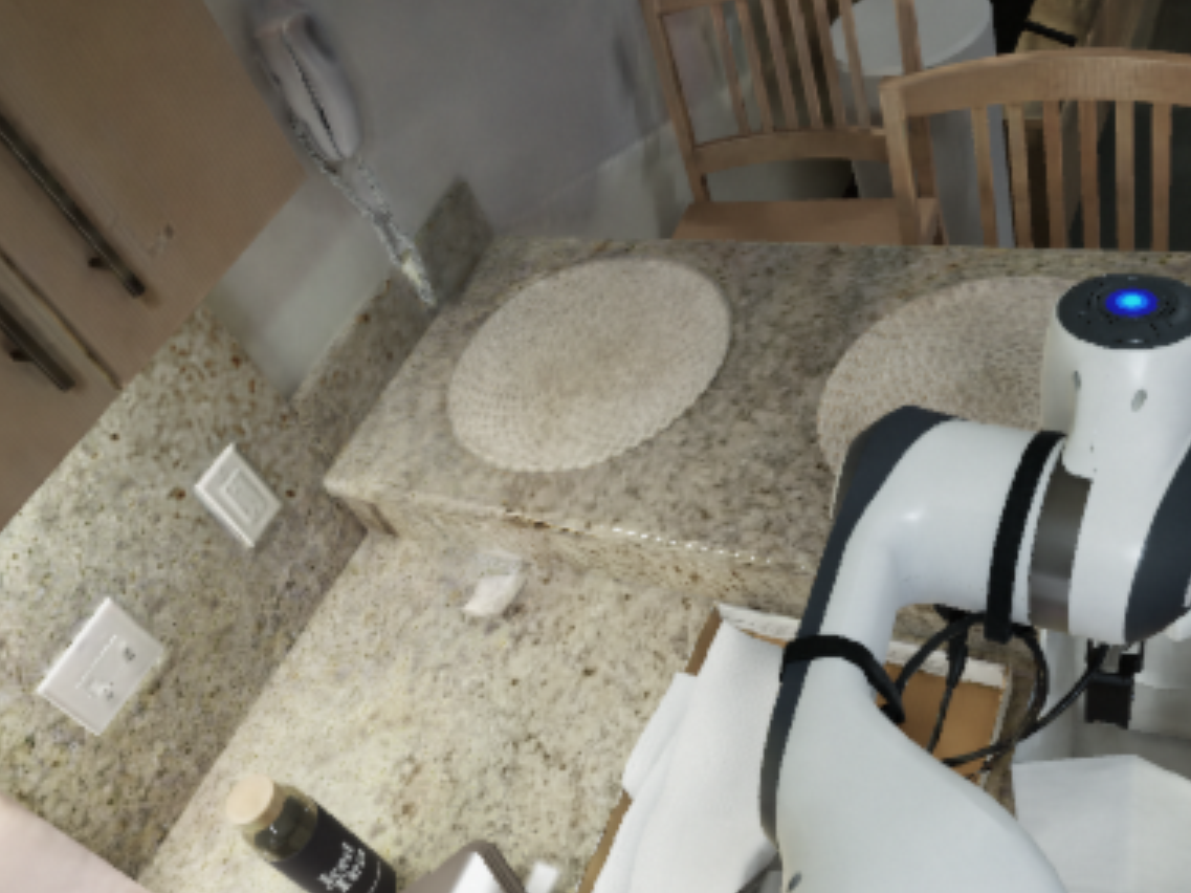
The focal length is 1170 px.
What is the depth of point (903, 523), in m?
0.570
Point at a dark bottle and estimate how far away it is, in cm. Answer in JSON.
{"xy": [328, 866], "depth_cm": 114.0}
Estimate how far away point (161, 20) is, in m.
0.910
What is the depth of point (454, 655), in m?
1.421
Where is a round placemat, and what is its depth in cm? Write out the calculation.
Location: (648, 366)
Edges: (459, 444), (717, 283)
Span in the image = √((717 − 459)² + (444 − 283)²) = 304 px
Real span ≈ 39.4 cm
Distance from the camera = focal length × real span / span in the image = 1170 × 39.4 / 304 = 151.6 cm
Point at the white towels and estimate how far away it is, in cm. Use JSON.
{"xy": [652, 762], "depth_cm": 117.8}
